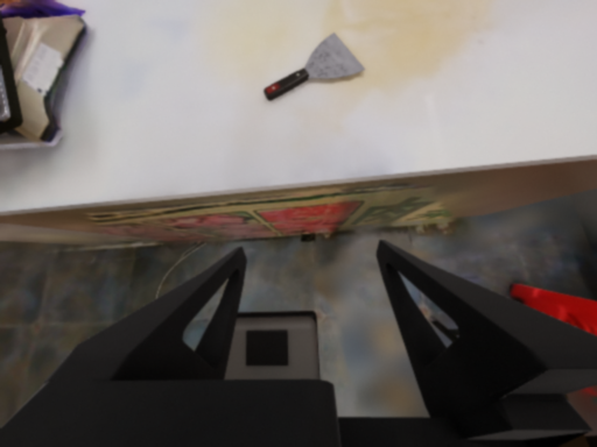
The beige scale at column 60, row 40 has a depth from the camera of 41 cm.
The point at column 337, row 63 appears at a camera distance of 38 cm.
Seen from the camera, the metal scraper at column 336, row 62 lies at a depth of 38 cm.
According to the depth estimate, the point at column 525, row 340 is 4 cm from the camera.
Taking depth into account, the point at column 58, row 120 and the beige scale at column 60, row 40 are 19 cm apart.
